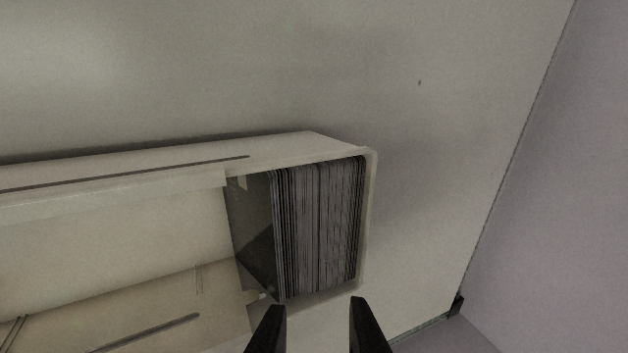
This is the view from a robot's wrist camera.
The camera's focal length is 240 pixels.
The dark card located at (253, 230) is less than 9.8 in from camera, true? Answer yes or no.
yes
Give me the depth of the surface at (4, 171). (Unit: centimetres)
10.1 cm
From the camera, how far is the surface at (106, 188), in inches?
3.0 in
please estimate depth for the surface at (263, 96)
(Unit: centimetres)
14.5 cm
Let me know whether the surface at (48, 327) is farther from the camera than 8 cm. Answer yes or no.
yes
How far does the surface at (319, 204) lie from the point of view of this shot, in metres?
0.123 m
